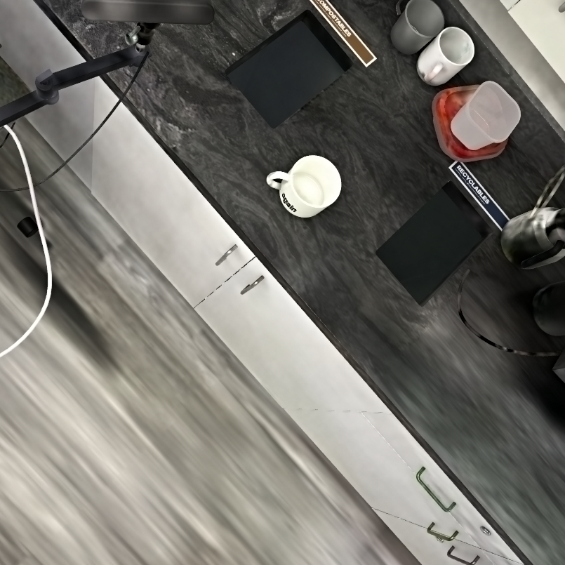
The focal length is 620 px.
**Question:** camera to the dark grey mug at pixel (418,20) distance pls
Round it.
**Answer:** ~4 feet

**Question:** What distance separates point (161,393) from the camera? Round it.
**Answer:** ~6 feet

**Question:** Compare the depth of point (401,180) and point (142,204); which is closer to the camera?
**Answer:** point (401,180)

**Question:** Could you work out the distance between point (461,145) and point (161,393)? Round it.
**Answer:** ~4 feet

**Question:** i need the depth for the metallic jug at pixel (548,234)
Round it.
**Answer:** ~4 feet

**Question:** Say the depth of the white mug at pixel (460,53). Round it.
**Answer:** ~4 feet

**Question:** Has point (147,199) got more than 2.6 feet of space between it and the camera? Yes or no?
**Answer:** yes

